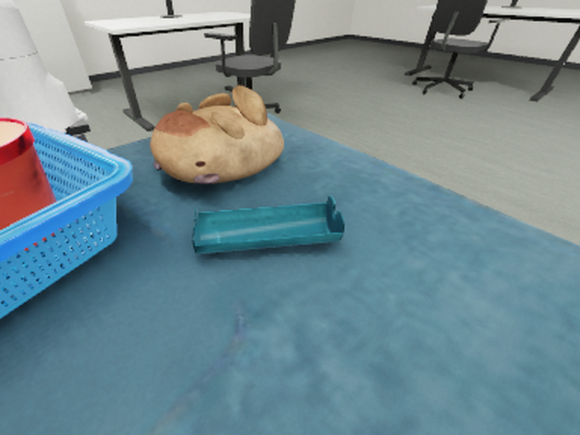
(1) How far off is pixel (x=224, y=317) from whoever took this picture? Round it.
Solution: 26 centimeters.
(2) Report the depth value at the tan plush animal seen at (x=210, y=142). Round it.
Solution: 37 centimeters.
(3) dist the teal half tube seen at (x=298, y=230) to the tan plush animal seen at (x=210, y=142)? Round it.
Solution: 17 centimeters.
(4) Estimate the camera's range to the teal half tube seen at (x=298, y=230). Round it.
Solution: 36 centimeters.
